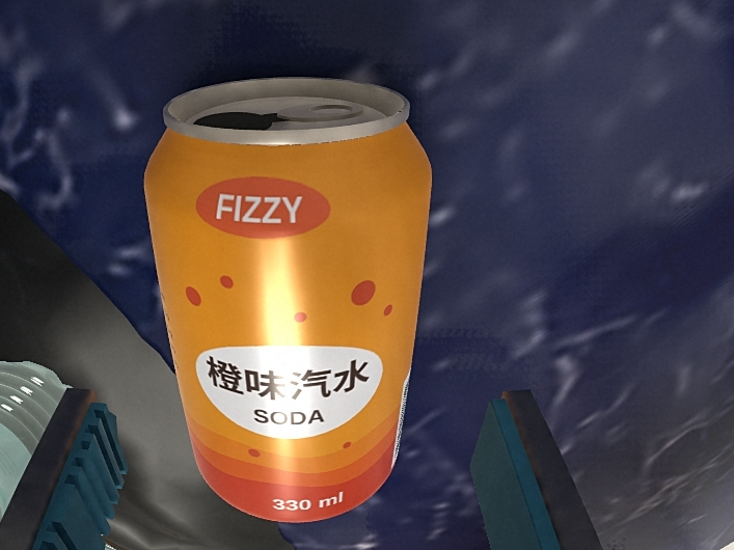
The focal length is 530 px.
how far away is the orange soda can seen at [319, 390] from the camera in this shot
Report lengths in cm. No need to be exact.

11 centimetres.

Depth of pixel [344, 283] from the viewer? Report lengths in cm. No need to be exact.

10 centimetres.

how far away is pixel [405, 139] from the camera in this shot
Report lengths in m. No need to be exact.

0.11 metres.

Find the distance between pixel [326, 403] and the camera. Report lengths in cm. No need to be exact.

12 centimetres.

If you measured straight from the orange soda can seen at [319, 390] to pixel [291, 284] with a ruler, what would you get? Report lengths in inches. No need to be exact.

1 inch.

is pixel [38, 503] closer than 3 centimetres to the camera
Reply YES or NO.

NO.

